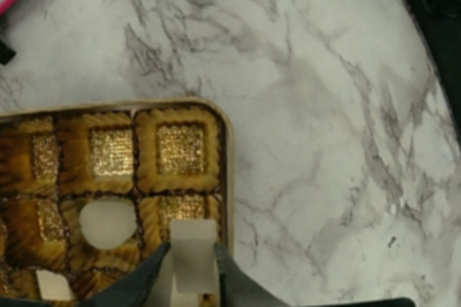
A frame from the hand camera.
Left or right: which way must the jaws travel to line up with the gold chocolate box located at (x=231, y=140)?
right

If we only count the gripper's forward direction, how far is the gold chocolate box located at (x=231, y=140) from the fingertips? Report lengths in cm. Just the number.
4.1

